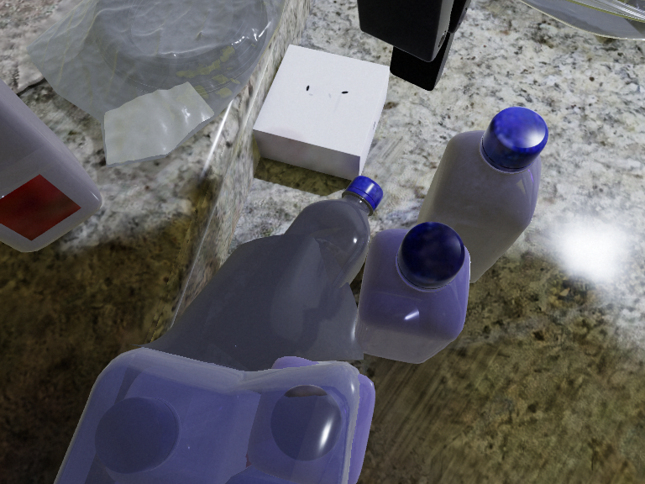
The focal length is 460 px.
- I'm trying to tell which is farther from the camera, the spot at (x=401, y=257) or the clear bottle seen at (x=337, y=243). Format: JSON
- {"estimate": "clear bottle seen at (x=337, y=243)"}
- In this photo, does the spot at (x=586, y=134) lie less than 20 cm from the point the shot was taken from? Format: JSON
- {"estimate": false}
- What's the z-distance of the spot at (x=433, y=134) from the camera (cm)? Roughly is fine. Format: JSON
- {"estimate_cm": 45}
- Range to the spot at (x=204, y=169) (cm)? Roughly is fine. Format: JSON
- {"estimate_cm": 31}
